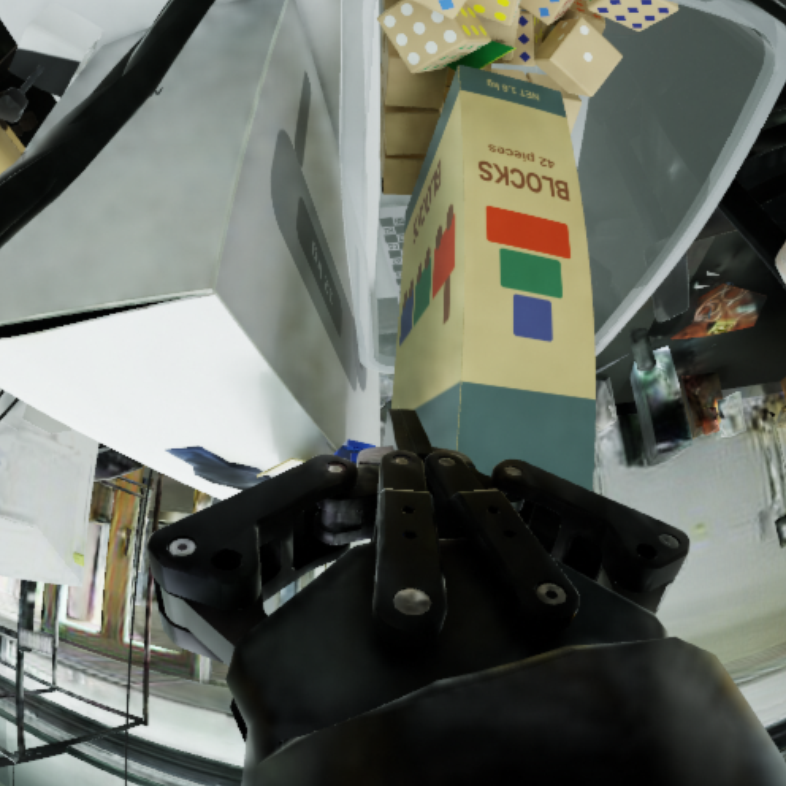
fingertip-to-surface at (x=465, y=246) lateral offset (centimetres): right 5.3
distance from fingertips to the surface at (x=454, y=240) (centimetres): 16.1
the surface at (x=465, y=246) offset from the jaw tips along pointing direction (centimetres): 10.9
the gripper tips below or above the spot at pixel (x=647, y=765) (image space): above
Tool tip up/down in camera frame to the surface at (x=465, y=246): up
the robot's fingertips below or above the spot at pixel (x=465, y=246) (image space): below
